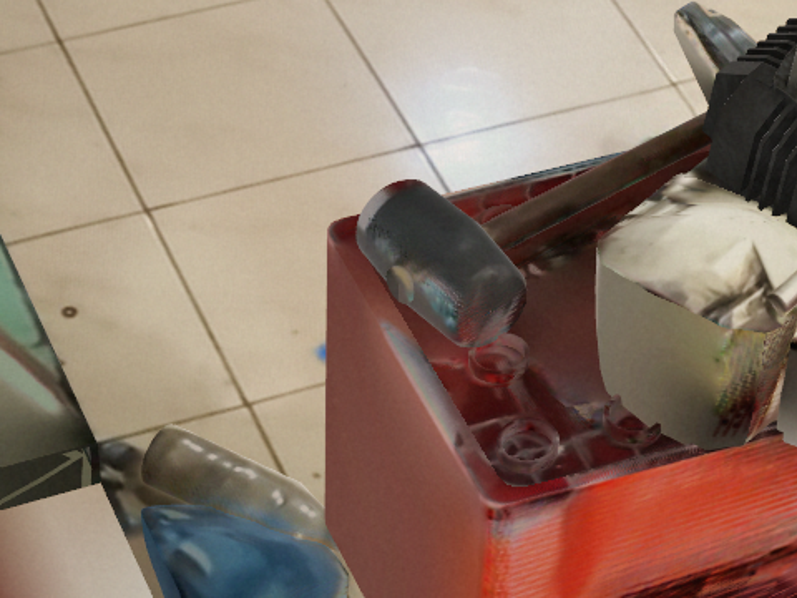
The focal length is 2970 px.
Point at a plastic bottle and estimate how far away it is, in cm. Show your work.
Location: (211, 482)
Endpoints: (236, 516), (260, 463)
Apparent size = sqrt((260 - 236)^2 + (516 - 463)^2) = 58 px
True size ≈ 5.5 cm
Distance = focal length * true size / apparent size = 2970 * 5.5 / 58 = 281.6 cm
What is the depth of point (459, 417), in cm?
173.4
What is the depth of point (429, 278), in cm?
175.6
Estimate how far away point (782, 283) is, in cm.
166.8
